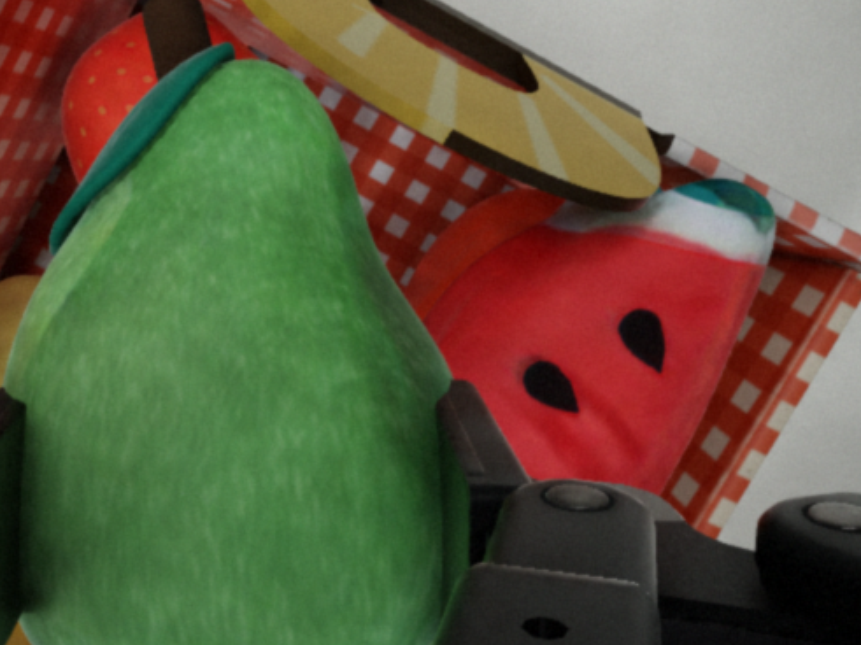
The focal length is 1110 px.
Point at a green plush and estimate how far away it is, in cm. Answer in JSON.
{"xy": [202, 367], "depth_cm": 11.5}
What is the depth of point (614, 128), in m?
0.19
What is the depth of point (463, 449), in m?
0.10
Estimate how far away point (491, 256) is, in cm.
19.8
